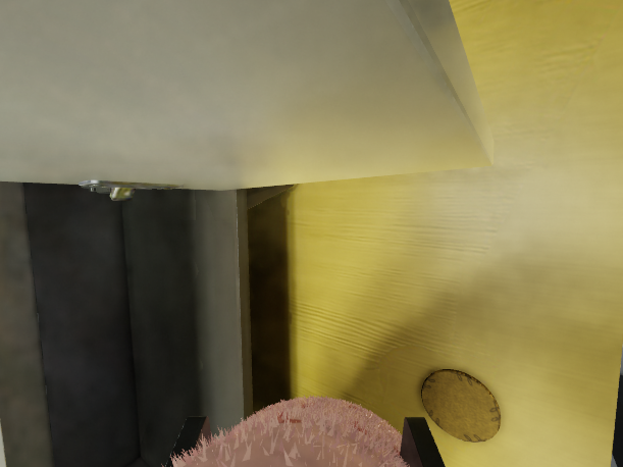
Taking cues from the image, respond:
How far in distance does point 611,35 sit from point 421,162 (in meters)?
0.229

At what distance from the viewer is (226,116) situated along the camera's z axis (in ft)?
0.214

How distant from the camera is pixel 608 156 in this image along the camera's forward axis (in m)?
0.228

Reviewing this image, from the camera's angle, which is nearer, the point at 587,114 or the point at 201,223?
the point at 587,114

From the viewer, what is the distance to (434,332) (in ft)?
1.055

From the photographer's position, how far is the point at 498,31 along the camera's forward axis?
26.1cm

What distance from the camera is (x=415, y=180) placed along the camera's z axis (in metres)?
0.318

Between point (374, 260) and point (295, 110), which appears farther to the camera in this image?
point (374, 260)

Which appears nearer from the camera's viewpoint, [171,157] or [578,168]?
[171,157]

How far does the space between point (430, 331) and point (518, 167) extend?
0.636 feet

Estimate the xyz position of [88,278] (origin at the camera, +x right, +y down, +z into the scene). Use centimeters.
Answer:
(-35.3, 7.1, 44.6)

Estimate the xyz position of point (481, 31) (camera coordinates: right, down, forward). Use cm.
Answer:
(16.3, -19.4, 26.8)

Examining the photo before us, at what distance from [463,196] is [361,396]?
0.293 meters

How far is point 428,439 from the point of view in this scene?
0.294ft

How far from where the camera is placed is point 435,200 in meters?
0.307

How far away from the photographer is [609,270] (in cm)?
23.4

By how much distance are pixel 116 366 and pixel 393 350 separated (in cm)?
46.5
